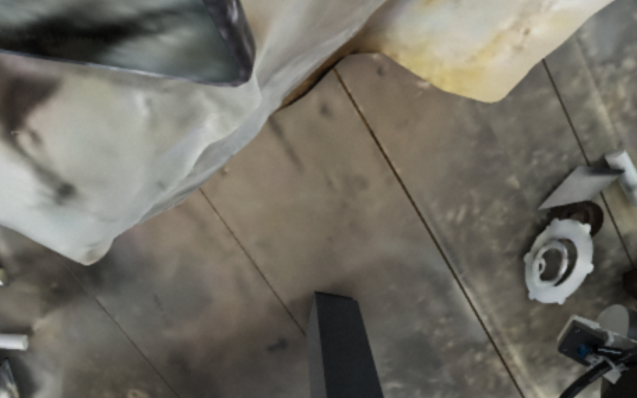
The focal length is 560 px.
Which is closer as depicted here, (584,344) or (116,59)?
(116,59)

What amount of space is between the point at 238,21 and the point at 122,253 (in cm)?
55.1

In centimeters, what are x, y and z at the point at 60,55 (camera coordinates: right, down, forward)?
(-6.5, -3.6, 14.1)

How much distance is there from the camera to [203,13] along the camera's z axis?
4.59 inches

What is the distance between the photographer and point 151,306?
0.65 meters

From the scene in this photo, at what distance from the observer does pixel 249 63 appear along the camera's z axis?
139mm

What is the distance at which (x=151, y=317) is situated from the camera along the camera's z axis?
65.0 cm

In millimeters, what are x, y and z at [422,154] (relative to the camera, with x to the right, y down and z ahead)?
(110, -46, 617)

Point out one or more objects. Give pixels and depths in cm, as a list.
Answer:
- toothed washer (552, 292): 66.3 cm
- smooth metal shaft (630, 190): 62.3 cm

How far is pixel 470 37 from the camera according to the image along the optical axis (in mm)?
489

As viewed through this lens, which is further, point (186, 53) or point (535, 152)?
point (535, 152)

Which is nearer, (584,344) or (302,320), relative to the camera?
(584,344)

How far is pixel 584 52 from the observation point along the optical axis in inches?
23.60

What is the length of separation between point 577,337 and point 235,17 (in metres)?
0.50

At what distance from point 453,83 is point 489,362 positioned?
357mm

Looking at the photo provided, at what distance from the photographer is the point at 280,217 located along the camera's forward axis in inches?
24.65

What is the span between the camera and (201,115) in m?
0.16

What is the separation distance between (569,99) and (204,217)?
40.5 centimetres
